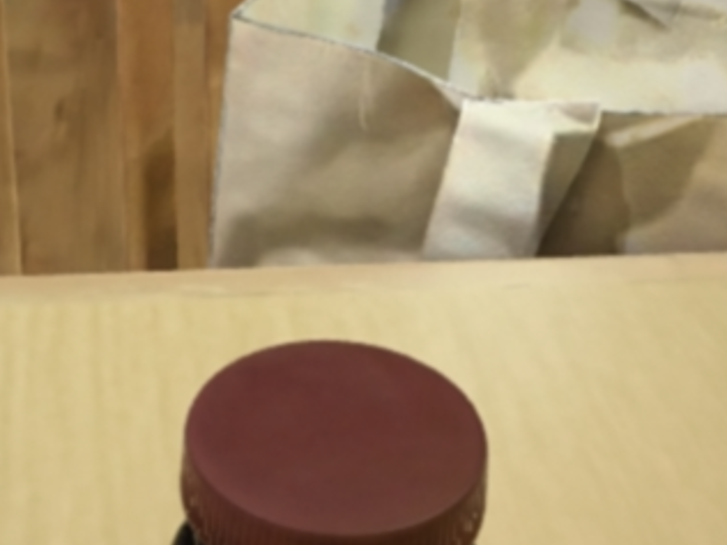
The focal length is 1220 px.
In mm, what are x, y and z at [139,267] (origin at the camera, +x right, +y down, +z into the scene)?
(-123, -2, 658)

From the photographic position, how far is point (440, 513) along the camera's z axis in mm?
151

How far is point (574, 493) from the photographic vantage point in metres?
0.293

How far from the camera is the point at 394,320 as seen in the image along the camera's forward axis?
13.68 inches

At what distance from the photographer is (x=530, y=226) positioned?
15.95 inches

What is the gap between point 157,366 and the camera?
1.055 feet

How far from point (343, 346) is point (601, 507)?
132mm

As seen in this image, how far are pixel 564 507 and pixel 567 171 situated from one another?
14.1 centimetres

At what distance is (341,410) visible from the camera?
0.166 meters

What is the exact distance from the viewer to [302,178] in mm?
448

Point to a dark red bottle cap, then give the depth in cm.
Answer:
[337,520], 14.8 cm

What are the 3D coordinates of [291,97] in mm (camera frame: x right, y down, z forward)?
(-26, -63, 434)

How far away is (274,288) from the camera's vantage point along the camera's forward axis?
35.7 cm

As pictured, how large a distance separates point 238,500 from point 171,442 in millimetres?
151

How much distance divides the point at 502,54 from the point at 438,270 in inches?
10.01
